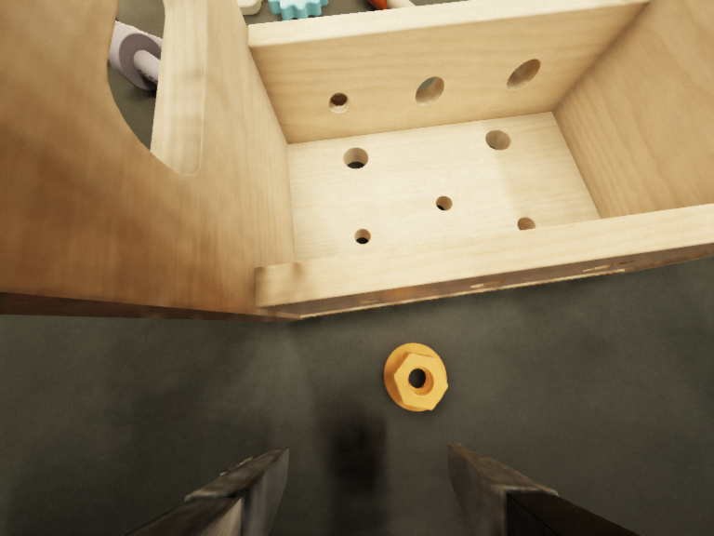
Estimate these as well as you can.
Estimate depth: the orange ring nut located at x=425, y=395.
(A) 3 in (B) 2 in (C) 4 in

(C) 4 in

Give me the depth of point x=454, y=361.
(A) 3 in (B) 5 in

(B) 5 in

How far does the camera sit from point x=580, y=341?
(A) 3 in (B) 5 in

(B) 5 in

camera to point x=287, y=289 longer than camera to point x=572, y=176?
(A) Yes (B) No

(B) No

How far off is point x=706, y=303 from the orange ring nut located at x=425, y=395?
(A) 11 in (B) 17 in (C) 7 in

(C) 7 in

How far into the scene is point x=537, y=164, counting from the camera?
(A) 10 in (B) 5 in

(B) 5 in

